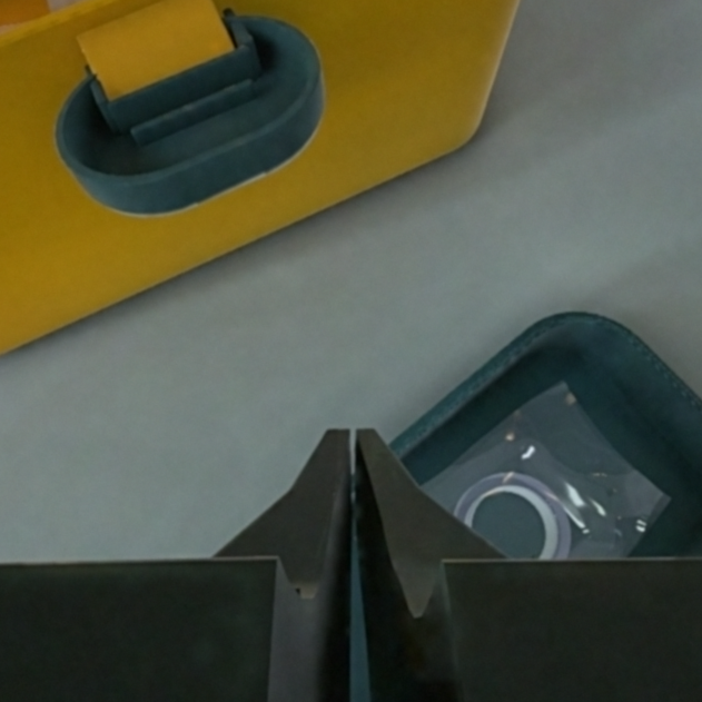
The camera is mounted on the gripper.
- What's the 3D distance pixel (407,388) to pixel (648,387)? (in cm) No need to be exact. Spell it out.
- Seven centimetres.
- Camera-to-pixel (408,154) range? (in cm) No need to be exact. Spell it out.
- Twenty-four centimetres.
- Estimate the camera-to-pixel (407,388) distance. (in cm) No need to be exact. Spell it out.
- Twenty-four centimetres.
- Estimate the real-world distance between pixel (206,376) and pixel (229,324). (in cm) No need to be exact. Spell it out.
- Two centimetres.
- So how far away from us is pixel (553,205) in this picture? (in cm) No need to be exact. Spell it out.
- Twenty-five centimetres.
